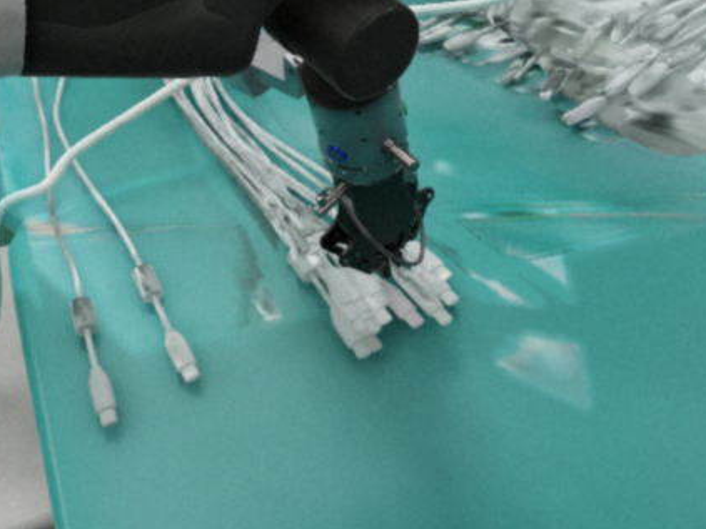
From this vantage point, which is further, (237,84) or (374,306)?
(374,306)

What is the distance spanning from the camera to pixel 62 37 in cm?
47.4

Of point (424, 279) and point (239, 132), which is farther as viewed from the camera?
point (239, 132)

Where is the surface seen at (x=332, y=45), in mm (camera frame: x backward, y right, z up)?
(-521, -10, 115)

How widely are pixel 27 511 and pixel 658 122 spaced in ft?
2.81

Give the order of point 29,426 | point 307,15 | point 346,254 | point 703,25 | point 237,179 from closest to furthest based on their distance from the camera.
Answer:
point 307,15 < point 346,254 < point 237,179 < point 703,25 < point 29,426

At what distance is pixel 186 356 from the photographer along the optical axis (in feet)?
2.47

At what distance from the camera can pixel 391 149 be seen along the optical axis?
60.8 centimetres

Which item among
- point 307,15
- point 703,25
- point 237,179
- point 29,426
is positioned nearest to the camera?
point 307,15

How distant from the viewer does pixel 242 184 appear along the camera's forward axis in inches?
34.47

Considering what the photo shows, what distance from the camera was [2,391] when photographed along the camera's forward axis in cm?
131.9

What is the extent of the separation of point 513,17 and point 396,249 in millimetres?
351

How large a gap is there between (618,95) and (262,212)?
351 millimetres

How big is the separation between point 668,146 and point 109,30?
1.873 feet

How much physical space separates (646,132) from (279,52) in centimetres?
38.3

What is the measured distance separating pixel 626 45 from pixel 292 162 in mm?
345

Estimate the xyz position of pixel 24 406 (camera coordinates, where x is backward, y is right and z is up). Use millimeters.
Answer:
(-1303, -428, -185)

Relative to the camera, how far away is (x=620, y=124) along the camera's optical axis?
899 millimetres

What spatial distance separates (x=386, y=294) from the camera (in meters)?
0.78

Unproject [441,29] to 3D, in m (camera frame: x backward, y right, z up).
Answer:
(-0.984, 0.088, 0.235)

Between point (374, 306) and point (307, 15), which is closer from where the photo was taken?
point (307, 15)

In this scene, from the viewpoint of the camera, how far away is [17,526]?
119.9cm

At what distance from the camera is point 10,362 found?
4.418 feet
